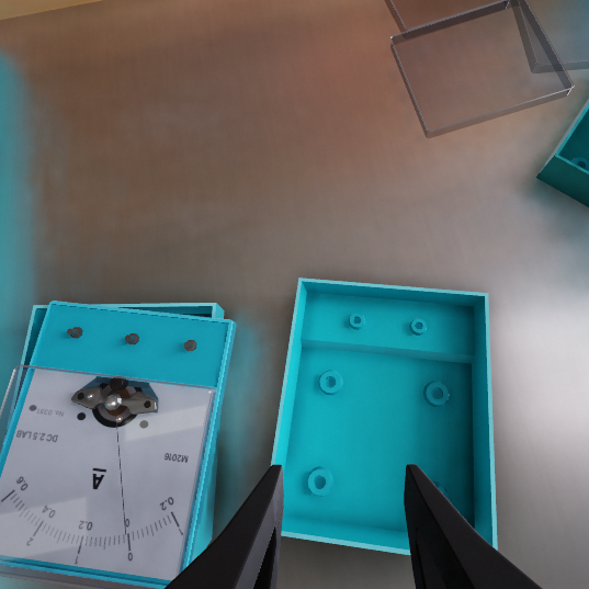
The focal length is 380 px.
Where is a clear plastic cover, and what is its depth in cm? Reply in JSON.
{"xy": [462, 86], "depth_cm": 24.4}
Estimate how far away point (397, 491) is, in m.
0.180
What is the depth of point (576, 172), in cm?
21.4
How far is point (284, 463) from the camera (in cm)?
18.5
